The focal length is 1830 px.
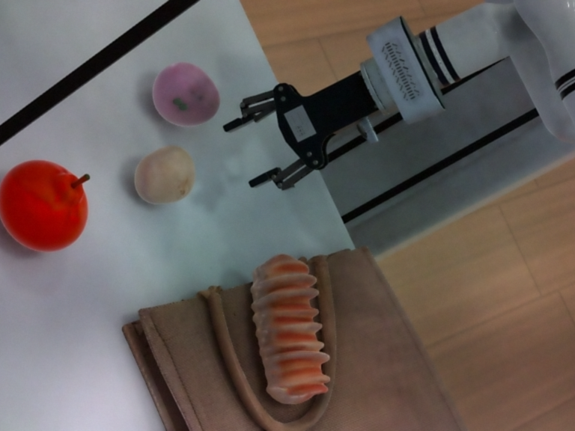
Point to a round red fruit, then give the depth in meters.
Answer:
[48,212], 1.614 meters

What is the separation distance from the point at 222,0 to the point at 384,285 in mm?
359

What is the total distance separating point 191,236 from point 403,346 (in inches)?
10.54

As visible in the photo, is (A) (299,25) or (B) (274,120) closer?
(B) (274,120)

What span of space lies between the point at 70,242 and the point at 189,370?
0.173 meters

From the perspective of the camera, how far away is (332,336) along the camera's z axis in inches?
72.72

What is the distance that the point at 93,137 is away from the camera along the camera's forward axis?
178.2 centimetres

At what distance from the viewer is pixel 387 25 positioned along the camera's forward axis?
5.492 feet

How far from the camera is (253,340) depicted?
70.68 inches

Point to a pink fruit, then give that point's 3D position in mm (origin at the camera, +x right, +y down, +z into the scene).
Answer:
(176,102), at (-110, -112, 1816)

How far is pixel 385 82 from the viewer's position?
5.715 ft

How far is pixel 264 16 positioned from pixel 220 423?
5.453 ft

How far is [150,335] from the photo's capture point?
1.697 metres

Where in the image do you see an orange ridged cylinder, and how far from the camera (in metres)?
(298,366), 1.768 metres

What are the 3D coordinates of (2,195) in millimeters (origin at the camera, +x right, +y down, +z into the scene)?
(-252, -18, 1626)

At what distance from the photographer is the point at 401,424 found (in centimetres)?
187.4

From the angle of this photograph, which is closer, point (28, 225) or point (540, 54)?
point (28, 225)

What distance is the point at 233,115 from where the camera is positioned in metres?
1.941

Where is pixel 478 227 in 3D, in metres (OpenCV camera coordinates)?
(0.362, 0.024, 3.477)

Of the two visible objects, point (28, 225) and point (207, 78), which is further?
point (207, 78)
